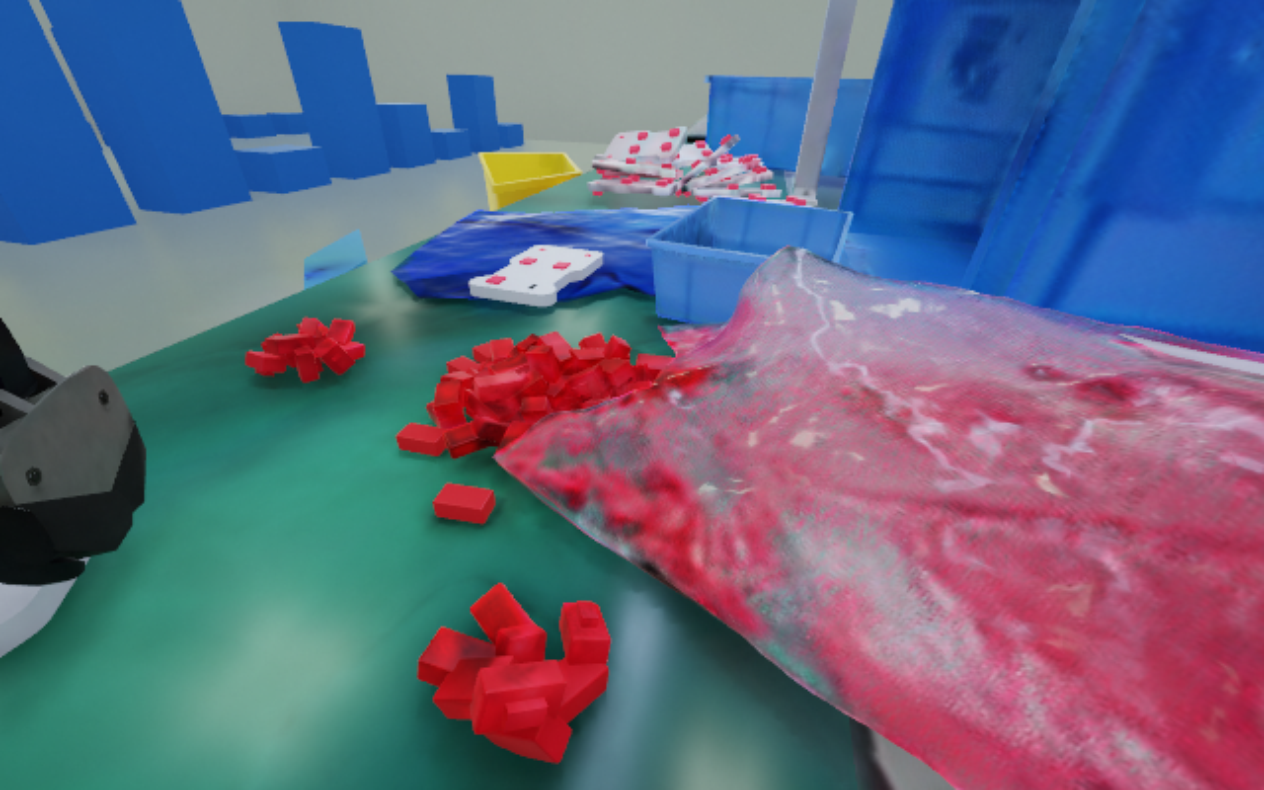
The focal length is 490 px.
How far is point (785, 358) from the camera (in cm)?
19.0
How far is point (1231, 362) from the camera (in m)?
0.138
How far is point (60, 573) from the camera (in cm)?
13.5
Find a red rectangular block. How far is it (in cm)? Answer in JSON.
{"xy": [457, 494], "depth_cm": 19.6}
